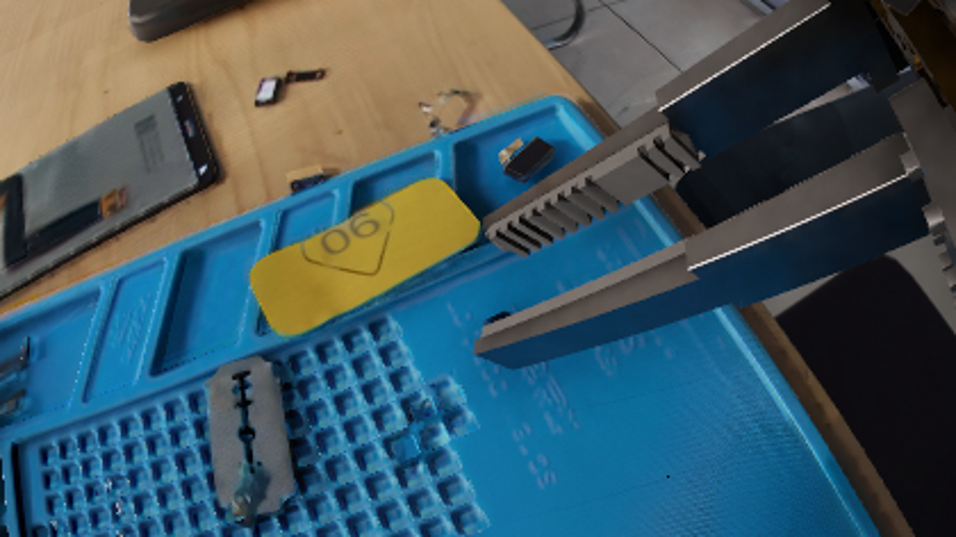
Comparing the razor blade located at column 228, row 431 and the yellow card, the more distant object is the yellow card.
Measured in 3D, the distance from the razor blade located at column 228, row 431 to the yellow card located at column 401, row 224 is 7.6 centimeters.
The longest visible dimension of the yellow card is 6.5 centimeters.
